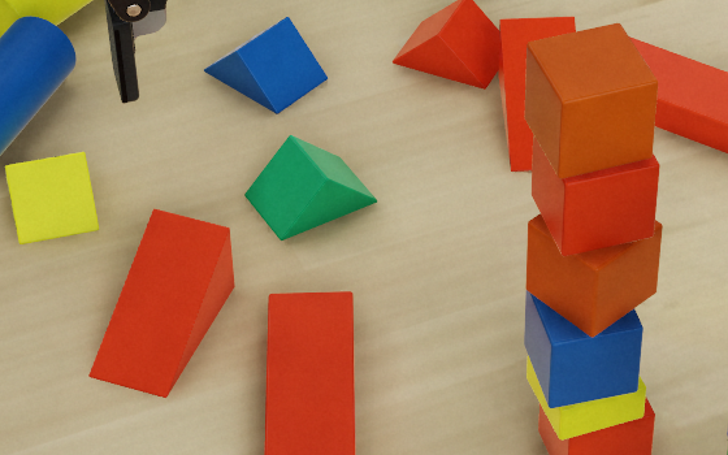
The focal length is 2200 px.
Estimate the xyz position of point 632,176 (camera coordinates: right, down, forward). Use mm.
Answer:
(77, -15, 632)

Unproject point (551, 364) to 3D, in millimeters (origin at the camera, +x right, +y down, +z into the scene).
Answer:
(57, 42, 669)

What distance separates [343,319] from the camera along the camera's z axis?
29.76 inches

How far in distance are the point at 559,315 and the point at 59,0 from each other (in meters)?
0.304

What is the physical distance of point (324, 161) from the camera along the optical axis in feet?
2.674

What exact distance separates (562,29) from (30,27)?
206 millimetres

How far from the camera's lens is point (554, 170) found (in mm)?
635

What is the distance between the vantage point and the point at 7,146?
83.5 cm

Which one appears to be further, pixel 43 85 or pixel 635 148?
pixel 43 85

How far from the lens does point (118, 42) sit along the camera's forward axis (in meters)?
0.766

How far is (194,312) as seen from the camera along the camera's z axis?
0.760 metres

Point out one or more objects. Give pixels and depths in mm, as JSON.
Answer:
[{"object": "small red triangle block", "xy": [455, 46], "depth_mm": 862}, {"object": "small yellow block", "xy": [57, 198], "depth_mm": 810}]

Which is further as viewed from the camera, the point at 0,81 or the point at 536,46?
the point at 0,81

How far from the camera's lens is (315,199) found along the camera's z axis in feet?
2.627

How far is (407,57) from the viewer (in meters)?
0.873

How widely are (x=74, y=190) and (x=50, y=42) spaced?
73 mm

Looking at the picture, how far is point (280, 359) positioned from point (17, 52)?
0.599 ft
